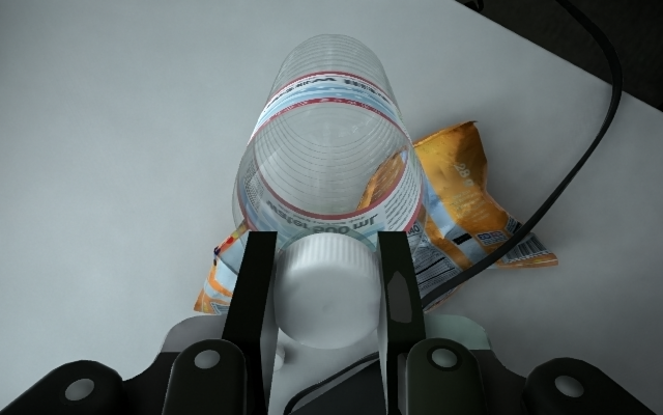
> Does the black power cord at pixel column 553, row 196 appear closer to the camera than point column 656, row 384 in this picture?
Yep
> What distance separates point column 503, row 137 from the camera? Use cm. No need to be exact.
34 centimetres
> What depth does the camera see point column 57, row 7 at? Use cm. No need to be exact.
29 centimetres
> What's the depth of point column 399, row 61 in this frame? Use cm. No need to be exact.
31 centimetres
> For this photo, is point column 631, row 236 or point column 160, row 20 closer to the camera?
Point column 160, row 20
